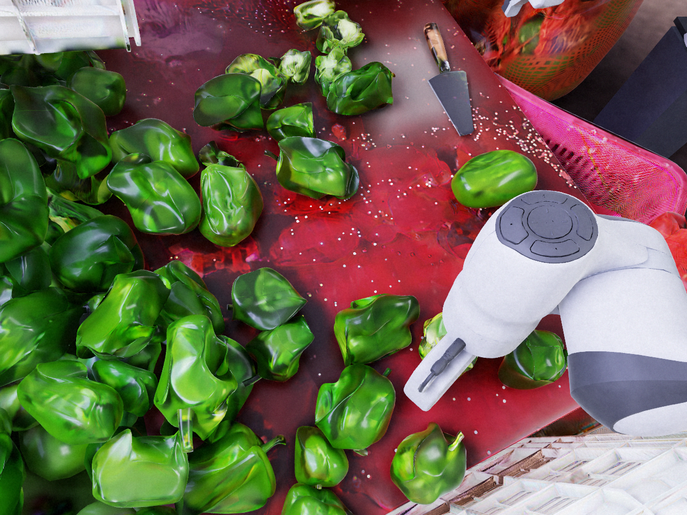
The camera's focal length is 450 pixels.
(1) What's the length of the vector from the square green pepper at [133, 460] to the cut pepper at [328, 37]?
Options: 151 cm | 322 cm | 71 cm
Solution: 71 cm
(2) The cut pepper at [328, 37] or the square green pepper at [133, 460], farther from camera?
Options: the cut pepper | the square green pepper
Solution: the cut pepper
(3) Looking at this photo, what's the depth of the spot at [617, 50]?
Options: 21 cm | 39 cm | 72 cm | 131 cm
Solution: 131 cm
